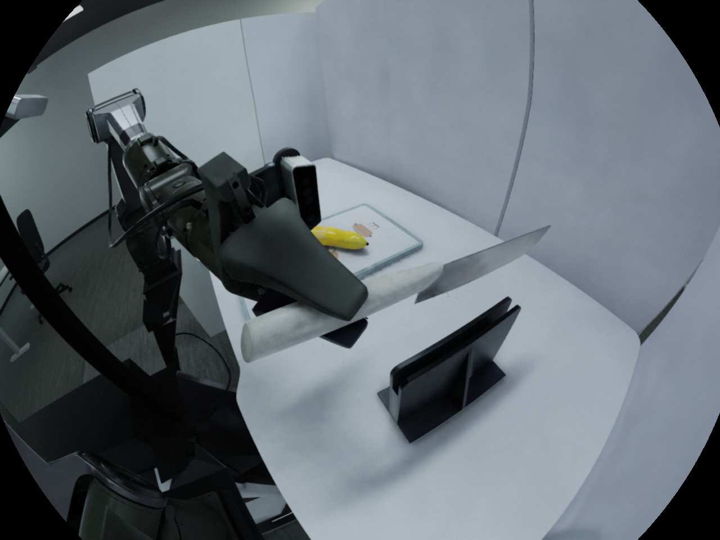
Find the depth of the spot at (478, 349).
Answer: The spot at (478, 349) appears at a camera distance of 9.7 inches.
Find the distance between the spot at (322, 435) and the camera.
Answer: The camera is separated from the spot at (322, 435) by 10.9 inches.
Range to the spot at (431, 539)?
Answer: From the lens, the spot at (431, 539) is about 6.7 inches away.
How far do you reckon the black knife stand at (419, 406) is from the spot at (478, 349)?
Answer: The distance from the black knife stand at (419, 406) to the spot at (478, 349) is 3.8 inches.
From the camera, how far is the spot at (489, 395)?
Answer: Along the camera's viewing axis, the spot at (489, 395) is 11.5 inches out.
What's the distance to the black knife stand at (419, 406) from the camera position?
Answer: Judging by eye, the black knife stand at (419, 406) is 10.7 inches from the camera.
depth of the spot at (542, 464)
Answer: The camera depth at the spot at (542, 464) is 8.1 inches.
